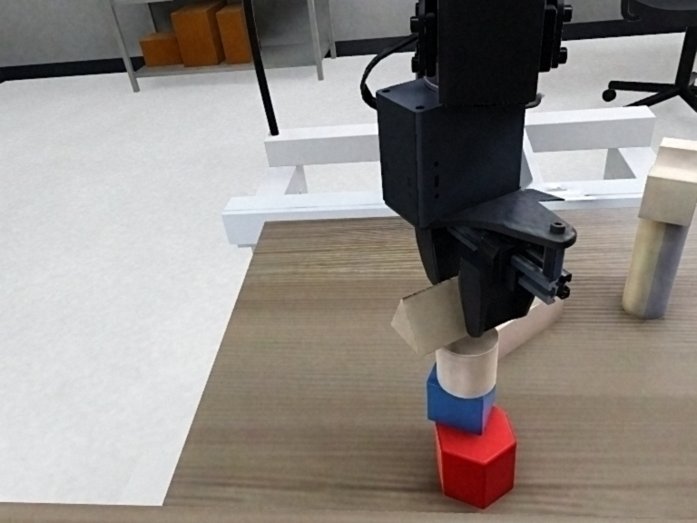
Operator: From the camera, how far is the wooden triangular wedge at (440, 315)? A rough figure will do. Use a full sentence.
Robot: In this image, the depth of the wooden triangular wedge at (440, 315) is roughly 25cm.
Operator: Please compare the wooden arch at (675, 160) and point (303, 176) and say which is nearer to the camera. Use a full sentence.
Robot: Of the wooden arch at (675, 160) and point (303, 176), the one in front from the camera's view is the wooden arch at (675, 160).
Operator: Judging from the image, how far is the wooden arch at (675, 160) from the red block at (470, 457)? A rough figure will do. Use a full sentence.
Robot: The 3D distance between the wooden arch at (675, 160) and the red block at (470, 457) comes to 24cm.
Operator: Report the depth value at the red block at (470, 457). A rough figure will do. Use a full sentence.
Robot: The depth of the red block at (470, 457) is 29cm.
Operator: How far into the scene is point (466, 458), counting from the camera? A rough figure will do. Use a full sentence.
Robot: The scene depth at point (466, 458) is 29cm.
